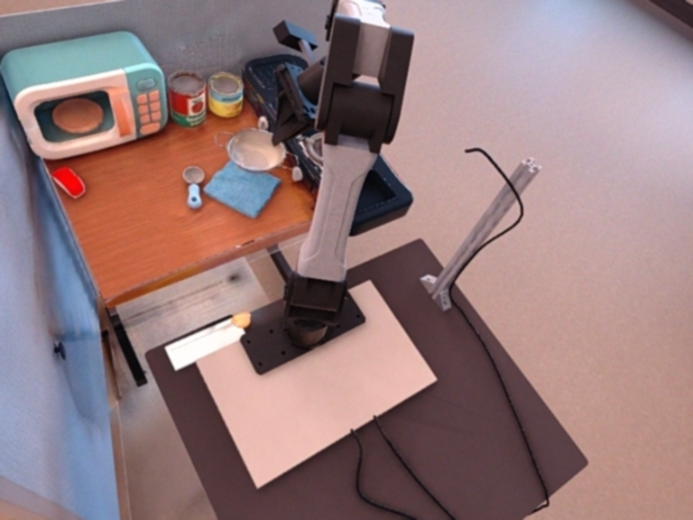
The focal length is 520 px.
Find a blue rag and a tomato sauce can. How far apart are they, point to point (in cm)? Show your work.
Blue rag: pixel (253, 186), depth ≈ 95.0 cm
Tomato sauce can: pixel (186, 108), depth ≈ 96.2 cm
Difference in the image plane ≈ 19.3 cm
Depth difference = 96.2 − 95.0 = 1.2 cm
Distance = √(difference in the image plane² + depth difference²) = √(19.3² + 1.2²) = 19.3 cm
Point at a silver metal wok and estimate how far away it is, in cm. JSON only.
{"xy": [253, 142], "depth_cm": 91.1}
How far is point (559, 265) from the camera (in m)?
1.980
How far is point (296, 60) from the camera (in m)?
1.106
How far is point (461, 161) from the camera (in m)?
2.170
